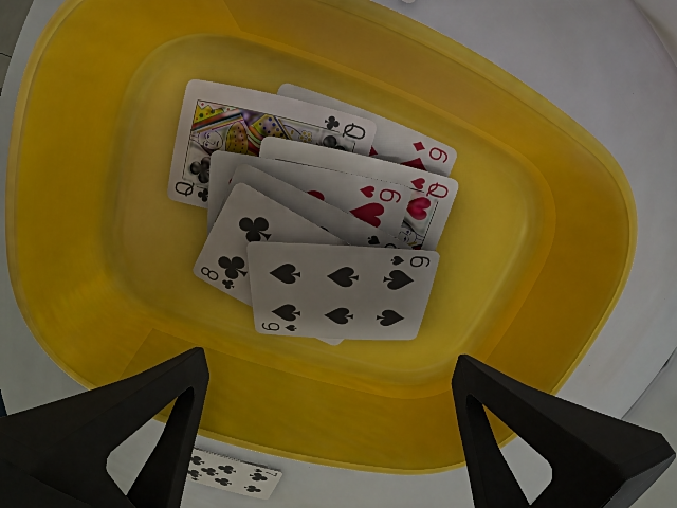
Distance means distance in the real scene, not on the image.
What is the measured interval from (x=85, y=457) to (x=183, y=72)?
14.3 centimetres

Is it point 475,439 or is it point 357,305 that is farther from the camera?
point 357,305

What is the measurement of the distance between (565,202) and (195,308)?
188mm

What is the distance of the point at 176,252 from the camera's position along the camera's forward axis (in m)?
0.151

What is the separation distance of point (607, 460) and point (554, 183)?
0.124 m

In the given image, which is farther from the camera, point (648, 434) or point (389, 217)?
point (389, 217)

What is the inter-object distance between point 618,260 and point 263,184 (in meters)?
0.149

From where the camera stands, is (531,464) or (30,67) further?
(531,464)

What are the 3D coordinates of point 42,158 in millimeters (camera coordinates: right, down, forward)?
(-106, -34, 85)

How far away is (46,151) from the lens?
0.279 ft

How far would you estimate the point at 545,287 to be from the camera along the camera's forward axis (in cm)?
14.4

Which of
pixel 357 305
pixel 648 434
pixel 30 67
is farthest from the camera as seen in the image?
pixel 357 305

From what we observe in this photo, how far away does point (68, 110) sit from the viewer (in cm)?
8.8

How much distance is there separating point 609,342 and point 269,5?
302 mm

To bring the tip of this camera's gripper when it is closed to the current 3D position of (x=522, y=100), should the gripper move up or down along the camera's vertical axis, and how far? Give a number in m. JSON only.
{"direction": "up", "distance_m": 0.082}

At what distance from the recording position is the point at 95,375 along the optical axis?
0.109 metres

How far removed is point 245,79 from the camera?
0.412 feet

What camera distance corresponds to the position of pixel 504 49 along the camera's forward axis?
0.417 ft

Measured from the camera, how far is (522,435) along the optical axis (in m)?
0.065

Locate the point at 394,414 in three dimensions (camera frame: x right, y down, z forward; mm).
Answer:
(29, 83, 161)

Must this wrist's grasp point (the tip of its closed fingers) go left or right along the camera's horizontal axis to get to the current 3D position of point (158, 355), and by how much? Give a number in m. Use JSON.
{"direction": "left", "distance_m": 0.080}

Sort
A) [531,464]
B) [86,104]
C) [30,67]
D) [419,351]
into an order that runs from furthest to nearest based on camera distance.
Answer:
[531,464] → [419,351] → [86,104] → [30,67]

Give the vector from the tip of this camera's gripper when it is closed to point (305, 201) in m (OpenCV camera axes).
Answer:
(-0.011, -0.061, 0.023)

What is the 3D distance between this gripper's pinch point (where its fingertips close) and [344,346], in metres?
0.066

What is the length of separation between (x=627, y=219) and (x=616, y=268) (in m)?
0.023

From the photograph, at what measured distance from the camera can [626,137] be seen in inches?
5.67

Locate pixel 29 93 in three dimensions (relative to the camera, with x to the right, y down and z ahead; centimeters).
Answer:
(-9.7, -5.0, 6.6)
